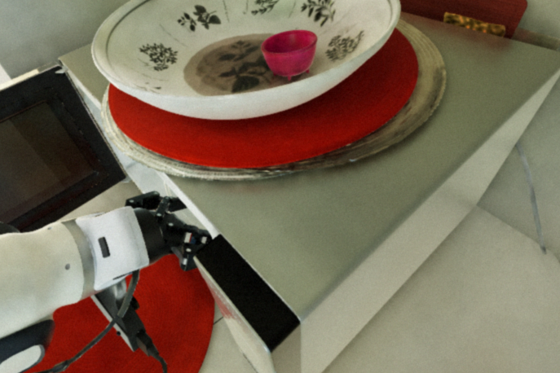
- Width across the pink container, please.
- 5.4 centimeters wide.
- Estimate the real-world distance between the pink container near (x=284, y=47) and the white bowl near (x=171, y=63).
- ~14.3 centimeters
